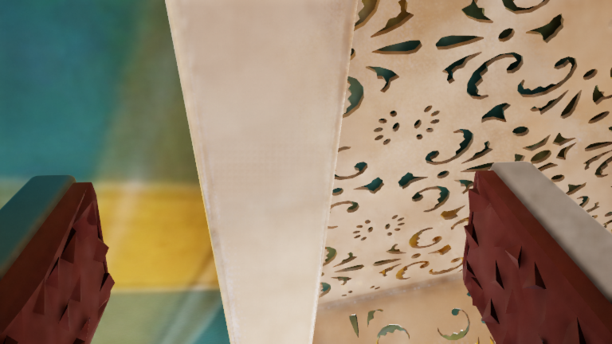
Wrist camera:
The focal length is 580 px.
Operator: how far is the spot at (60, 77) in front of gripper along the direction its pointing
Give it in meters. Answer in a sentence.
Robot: In the gripper's forward direction, the gap from the tips to the spot at (60, 77) measures 0.030 meters.
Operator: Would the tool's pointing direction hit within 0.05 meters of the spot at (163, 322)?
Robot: No
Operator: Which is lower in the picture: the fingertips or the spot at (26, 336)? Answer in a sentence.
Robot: The spot at (26, 336) is lower in the picture.
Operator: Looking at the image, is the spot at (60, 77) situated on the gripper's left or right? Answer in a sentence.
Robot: The side of the gripper that the spot at (60, 77) is on is the left.
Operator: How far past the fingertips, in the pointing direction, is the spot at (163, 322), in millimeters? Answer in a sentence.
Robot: The fingertips would draw even with the spot at (163, 322) after a forward move of 83 millimeters.
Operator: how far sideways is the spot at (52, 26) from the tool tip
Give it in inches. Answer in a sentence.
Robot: Measured left/right from the fingertips, the spot at (52, 26) sits 1.4 inches left.
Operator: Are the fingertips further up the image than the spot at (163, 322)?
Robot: Yes.
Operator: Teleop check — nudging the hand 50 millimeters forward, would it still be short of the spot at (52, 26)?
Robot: No
